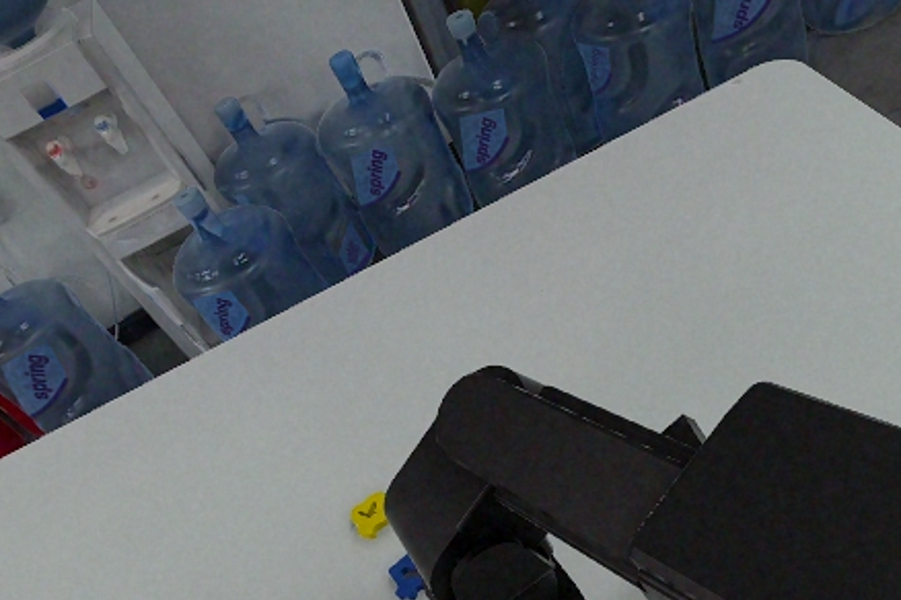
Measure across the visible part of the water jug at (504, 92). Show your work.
Real size ≈ 26.9 cm
Edges: (442, 122), (548, 72)
Size in pixels = √((548 − 442)² + (122 − 72)²) = 117 px
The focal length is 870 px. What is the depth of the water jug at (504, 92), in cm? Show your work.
Depth = focal length × real size ÷ size in pixels = 870 × 26.9 ÷ 117 = 200.0 cm
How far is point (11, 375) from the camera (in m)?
1.939
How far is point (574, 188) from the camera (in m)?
0.915
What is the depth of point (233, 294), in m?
1.828
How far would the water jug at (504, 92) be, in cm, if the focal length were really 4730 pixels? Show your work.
Depth = focal length × real size ÷ size in pixels = 4730 × 26.9 ÷ 117 = 1087.5 cm
